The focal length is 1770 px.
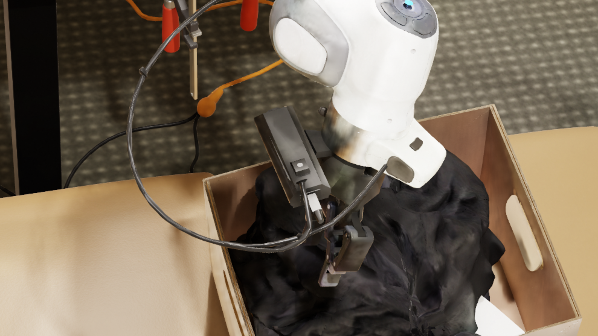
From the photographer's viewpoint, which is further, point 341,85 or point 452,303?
point 452,303

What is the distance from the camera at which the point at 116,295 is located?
2.393 meters

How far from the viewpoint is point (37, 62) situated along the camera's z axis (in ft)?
8.388

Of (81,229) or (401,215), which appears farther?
(81,229)

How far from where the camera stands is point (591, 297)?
8.185ft

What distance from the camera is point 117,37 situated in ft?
10.930

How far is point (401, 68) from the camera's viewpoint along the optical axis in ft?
5.780

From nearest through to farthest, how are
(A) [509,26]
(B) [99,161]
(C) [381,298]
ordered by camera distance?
1. (C) [381,298]
2. (B) [99,161]
3. (A) [509,26]

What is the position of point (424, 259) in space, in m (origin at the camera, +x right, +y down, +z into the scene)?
(0.149, 0.109, 2.104)

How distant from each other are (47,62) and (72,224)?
259mm

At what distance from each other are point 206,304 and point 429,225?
1.395 feet

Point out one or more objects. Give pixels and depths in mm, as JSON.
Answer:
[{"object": "flat white sheet", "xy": [488, 318], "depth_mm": 2154}]

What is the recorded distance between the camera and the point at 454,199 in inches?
87.26

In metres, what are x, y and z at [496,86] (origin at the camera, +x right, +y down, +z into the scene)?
(0.372, -0.154, 3.332)

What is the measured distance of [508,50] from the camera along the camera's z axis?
3.391 meters

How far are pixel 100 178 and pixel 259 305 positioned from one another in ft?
3.458

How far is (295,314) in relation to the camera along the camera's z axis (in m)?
2.106

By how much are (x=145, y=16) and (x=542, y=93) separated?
0.766m
